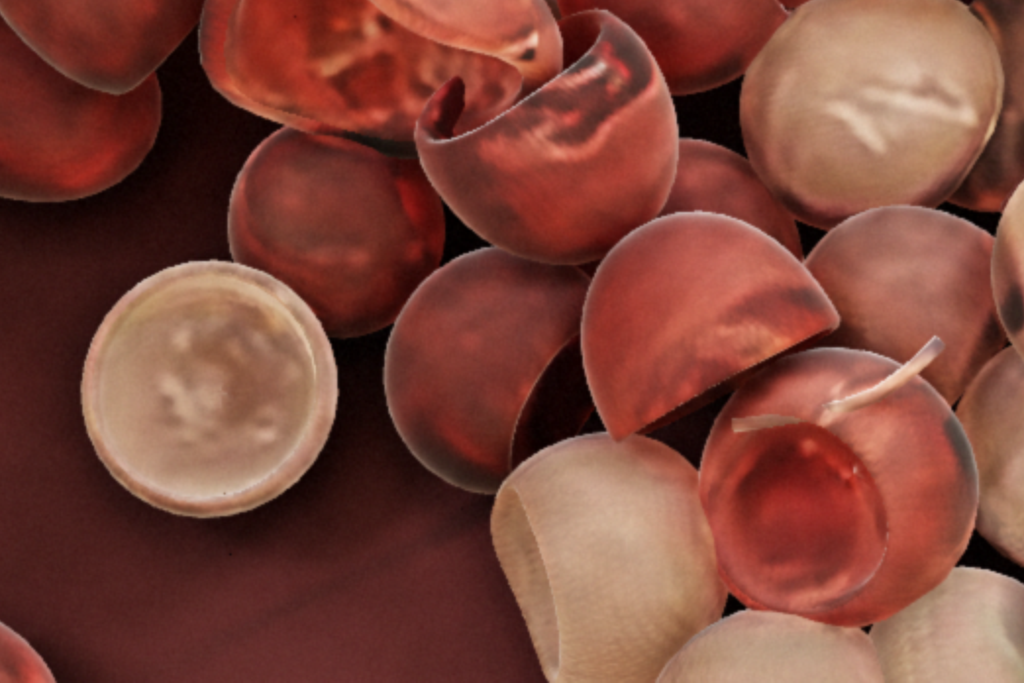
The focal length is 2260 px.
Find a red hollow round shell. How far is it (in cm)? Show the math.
Position in the image: (820, 464)
Edges: (804, 351), (874, 623)
Size in pixels = sqrt((874 - 804)^2 + (623 - 351)^2) = 281 px
True size: about 3.3 cm
Distance from the camera = focal length * true size / size in pixels = 2260 * 3.3 / 281 = 26.5 cm
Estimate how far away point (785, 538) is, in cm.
27.4
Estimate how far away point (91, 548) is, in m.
0.289
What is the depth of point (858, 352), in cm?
26.9
